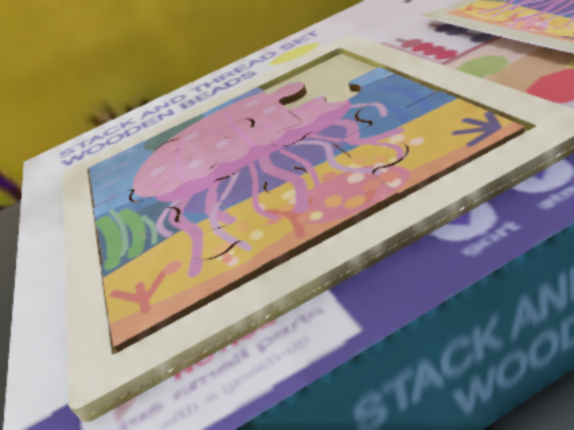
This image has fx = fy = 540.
Camera distance of the point at [484, 117], in centimetres? Tell me briefly.

Looks like 11.6 cm.

Calculate the distance from the wooden puzzle tray at [96, 389] to the point at [24, 294]. Report lengths in centimetres. Tell me briefly.

It comes to 5.1 cm.

How distant is the point at [55, 331] from the point at [399, 410], in centimetres? Tell me briefly.

The distance is about 7.1 cm.

